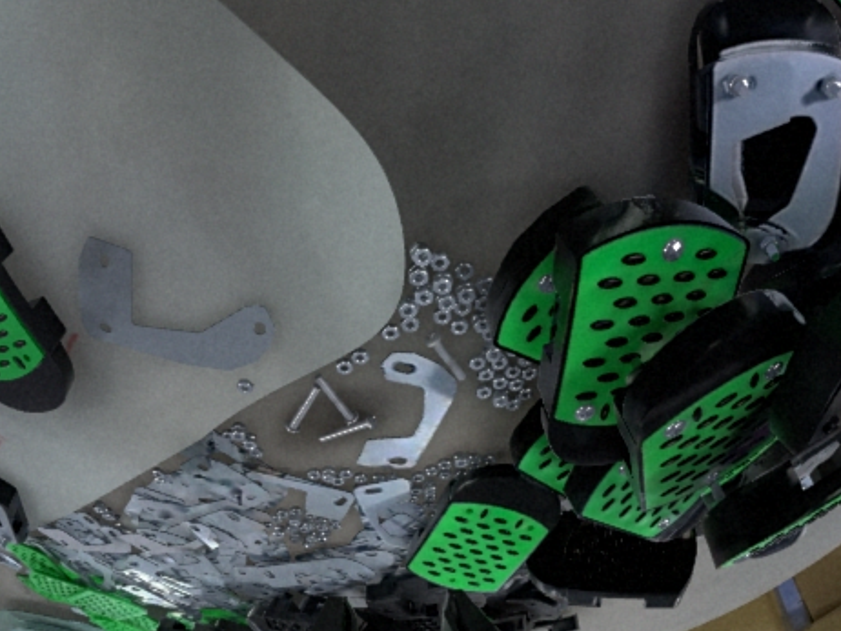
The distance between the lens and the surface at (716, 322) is 112 millimetres.
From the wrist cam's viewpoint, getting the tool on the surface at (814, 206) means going up.
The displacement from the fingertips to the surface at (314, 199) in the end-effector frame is 25 millimetres left, 85 millimetres up and 104 millimetres forward.
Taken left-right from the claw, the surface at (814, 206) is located 162 millimetres right.
